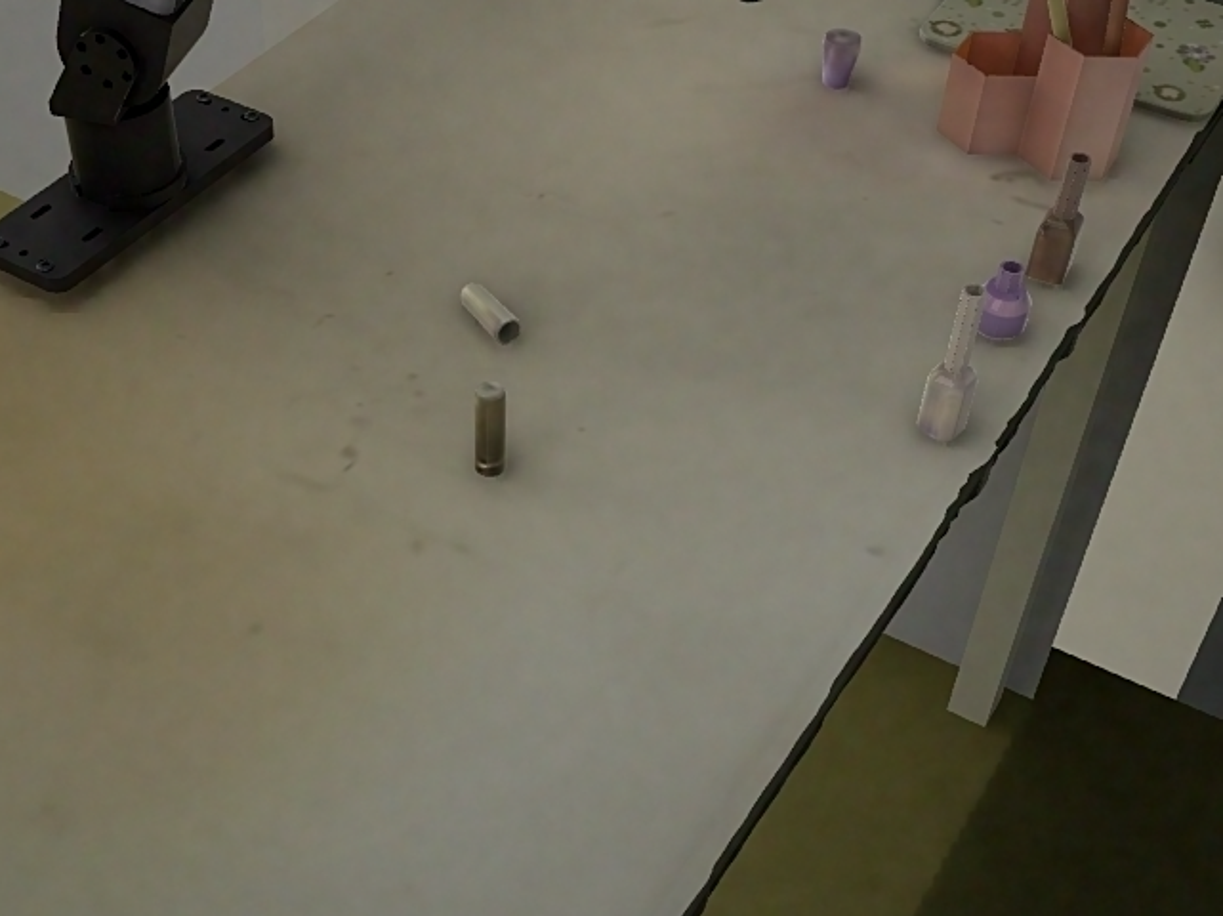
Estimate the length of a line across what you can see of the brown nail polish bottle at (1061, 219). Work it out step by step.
Real size ≈ 7.6 cm
Edge pixels: (1043, 282), (1082, 152)
Apparent size = √((1082 - 1043)² + (282 - 152)²) = 136 px
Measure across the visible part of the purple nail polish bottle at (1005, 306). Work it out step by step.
Real size ≈ 4.4 cm
Edge pixels: (1001, 339), (1011, 259)
Apparent size = √((1011 - 1001)² + (339 - 259)²) = 81 px
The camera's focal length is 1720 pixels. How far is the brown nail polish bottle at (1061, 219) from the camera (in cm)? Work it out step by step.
Distance = focal length · real size / apparent size = 1720 · 7.6 / 136 = 96.1 cm
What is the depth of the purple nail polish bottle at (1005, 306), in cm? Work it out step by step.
Distance = focal length · real size / apparent size = 1720 · 4.4 / 81 = 93.4 cm
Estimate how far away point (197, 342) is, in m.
0.957
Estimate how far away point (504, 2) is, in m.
1.218
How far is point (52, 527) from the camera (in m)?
0.857
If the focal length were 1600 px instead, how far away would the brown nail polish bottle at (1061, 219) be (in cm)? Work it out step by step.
Distance = focal length · real size / apparent size = 1600 · 7.6 / 136 = 89.4 cm
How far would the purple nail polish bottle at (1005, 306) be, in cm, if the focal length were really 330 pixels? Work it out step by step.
Distance = focal length · real size / apparent size = 330 · 4.4 / 81 = 17.9 cm
